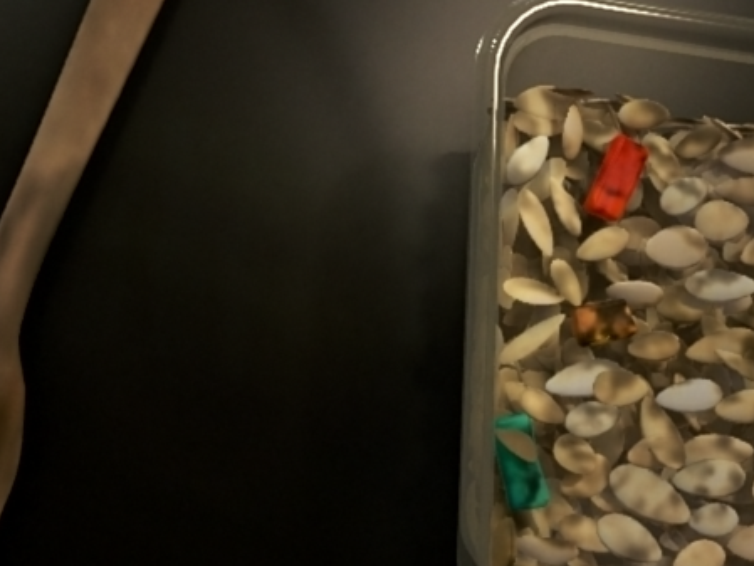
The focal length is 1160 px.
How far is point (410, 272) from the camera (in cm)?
36.4
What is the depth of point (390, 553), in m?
0.351
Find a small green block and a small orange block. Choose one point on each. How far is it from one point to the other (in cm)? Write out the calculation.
Small green block: pixel (528, 477), depth ≈ 32.0 cm
Small orange block: pixel (610, 321), depth ≈ 33.2 cm
Difference in the image plane ≈ 5.0 cm
Depth difference = 33.2 - 32.0 = 1.2 cm
Straight-line distance = sqrt(difference in the image plane^2 + depth difference^2) = sqrt(5.0^2 + 1.2^2) = 5.1 cm
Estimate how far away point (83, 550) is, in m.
0.330
